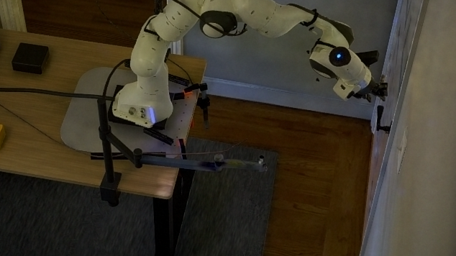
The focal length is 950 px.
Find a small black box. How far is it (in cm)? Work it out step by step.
Position in the image: (26, 61)
Edges: (14, 55), (47, 61)
Size in pixels = √((47 − 14)² + (61 − 55)²) = 34 px
Real size ≈ 12.8 cm
Distance = focal length × real size ÷ size in pixels = 950 × 12.8 ÷ 34 = 357.6 cm
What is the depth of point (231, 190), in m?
4.30
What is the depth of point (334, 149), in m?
4.46
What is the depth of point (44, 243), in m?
4.12
